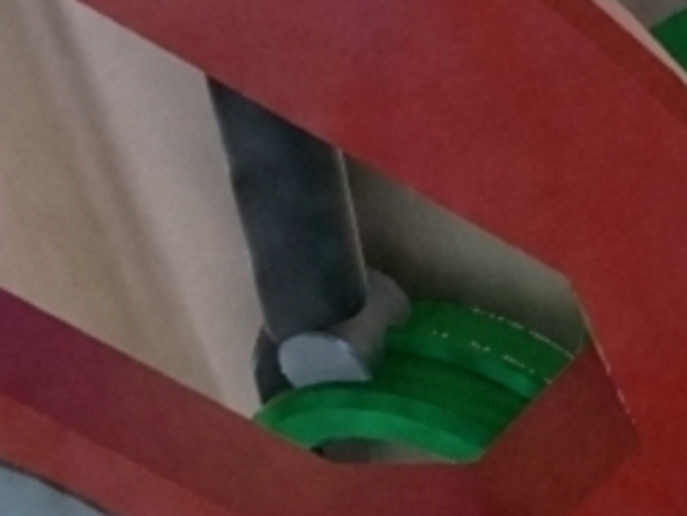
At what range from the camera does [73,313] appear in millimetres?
189

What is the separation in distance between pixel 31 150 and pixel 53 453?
0.099 m

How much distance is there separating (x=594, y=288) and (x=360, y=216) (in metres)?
0.087

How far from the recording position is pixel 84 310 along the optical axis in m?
0.189

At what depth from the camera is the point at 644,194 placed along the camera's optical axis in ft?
0.262

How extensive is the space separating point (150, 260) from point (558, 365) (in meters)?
0.036

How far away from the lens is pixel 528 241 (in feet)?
0.263

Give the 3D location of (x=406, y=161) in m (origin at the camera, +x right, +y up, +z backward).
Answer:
(0.002, 0.003, -0.079)

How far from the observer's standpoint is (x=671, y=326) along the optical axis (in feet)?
0.269

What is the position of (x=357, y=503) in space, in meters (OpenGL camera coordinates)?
(0.001, -0.010, -0.090)

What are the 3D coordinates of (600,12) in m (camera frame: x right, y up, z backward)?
(0.009, 0.008, -0.078)

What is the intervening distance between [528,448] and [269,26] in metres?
0.023

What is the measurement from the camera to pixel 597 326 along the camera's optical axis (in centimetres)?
8.2

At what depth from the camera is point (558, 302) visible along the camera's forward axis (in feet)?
0.540

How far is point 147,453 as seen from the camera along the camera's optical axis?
0.083 meters

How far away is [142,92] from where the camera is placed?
168 millimetres
